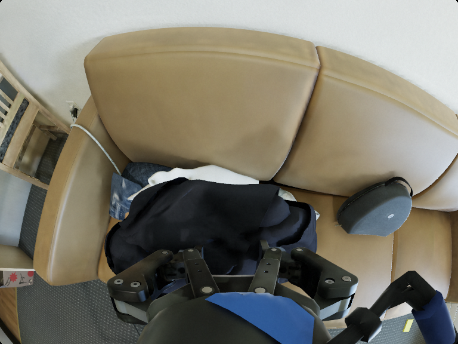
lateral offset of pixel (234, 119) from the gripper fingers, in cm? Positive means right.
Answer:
1.0
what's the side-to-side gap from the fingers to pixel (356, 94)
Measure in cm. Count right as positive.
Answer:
26.4
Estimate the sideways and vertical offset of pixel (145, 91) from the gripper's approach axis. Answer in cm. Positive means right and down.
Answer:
-20.3, -25.5
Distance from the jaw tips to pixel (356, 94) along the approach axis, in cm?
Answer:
15.2
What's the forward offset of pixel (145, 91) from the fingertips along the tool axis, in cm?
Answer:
24.3
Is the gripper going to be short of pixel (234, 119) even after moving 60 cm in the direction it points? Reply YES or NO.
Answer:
NO
